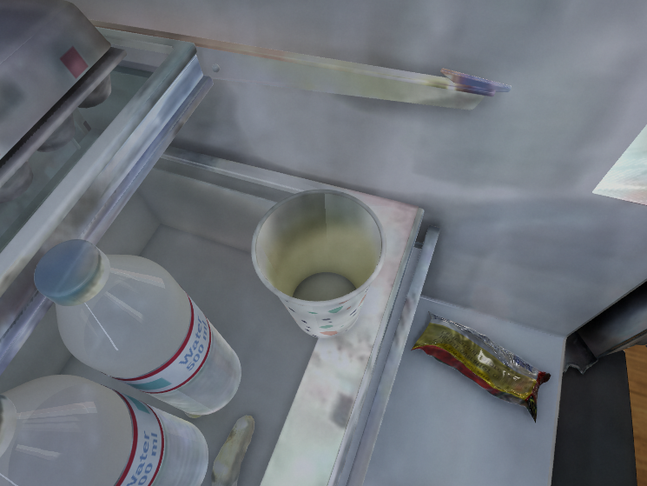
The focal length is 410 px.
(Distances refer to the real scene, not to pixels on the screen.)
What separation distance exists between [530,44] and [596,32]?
33 mm

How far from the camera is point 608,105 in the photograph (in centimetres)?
27.4

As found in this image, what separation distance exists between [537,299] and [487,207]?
0.175 metres

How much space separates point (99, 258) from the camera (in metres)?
0.173

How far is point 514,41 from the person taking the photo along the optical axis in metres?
0.259

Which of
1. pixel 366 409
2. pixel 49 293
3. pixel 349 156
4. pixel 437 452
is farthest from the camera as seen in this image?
pixel 437 452

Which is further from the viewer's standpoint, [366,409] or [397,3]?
[366,409]

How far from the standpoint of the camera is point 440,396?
518 millimetres

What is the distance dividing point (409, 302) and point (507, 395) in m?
0.197

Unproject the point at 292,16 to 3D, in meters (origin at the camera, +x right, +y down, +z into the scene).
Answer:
(-0.023, -0.163, 0.294)

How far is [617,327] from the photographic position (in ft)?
1.640

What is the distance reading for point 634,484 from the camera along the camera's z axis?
49.6cm

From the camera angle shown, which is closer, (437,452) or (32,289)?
(32,289)

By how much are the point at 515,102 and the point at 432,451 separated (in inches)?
15.52

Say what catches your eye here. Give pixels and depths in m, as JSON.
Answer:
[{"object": "paper cup", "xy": [297, 243], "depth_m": 0.338}, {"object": "water bottle", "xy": [142, 326], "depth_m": 0.193}, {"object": "snack pack", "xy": [492, 357], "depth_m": 0.504}]

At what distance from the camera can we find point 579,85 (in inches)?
10.59

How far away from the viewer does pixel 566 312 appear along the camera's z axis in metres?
0.495

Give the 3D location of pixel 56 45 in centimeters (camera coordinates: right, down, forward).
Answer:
(-15.0, -11.0, 22.3)
